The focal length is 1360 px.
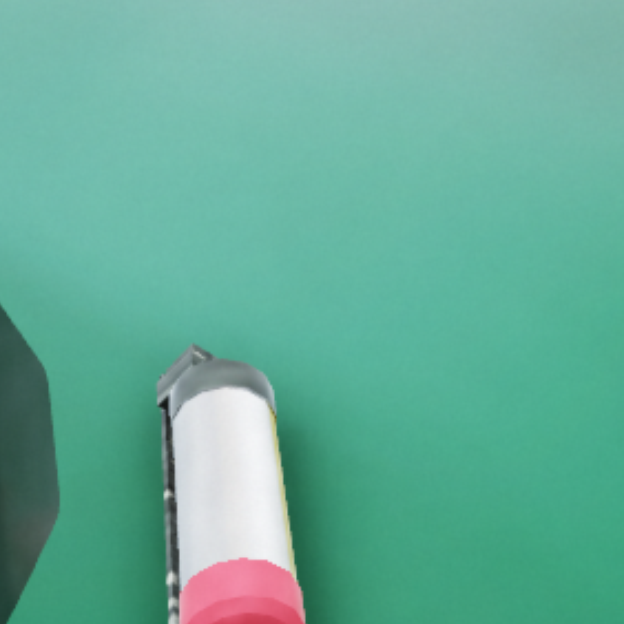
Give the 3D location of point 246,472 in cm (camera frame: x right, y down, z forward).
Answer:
(-1.0, 2.4, 20.2)

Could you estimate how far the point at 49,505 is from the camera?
0.100 meters

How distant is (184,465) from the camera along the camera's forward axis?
20.7 cm

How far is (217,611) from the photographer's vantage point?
0.594ft

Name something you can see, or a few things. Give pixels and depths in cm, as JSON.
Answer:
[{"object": "silver battery", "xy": [242, 481], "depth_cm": 20.0}]

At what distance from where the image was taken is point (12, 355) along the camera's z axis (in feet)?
0.296

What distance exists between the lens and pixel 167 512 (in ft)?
0.690

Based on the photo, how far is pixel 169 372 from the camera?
231mm

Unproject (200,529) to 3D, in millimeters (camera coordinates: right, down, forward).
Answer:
(-16, 31, 194)

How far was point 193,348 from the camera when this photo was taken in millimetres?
234

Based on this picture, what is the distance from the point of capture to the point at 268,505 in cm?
19.8
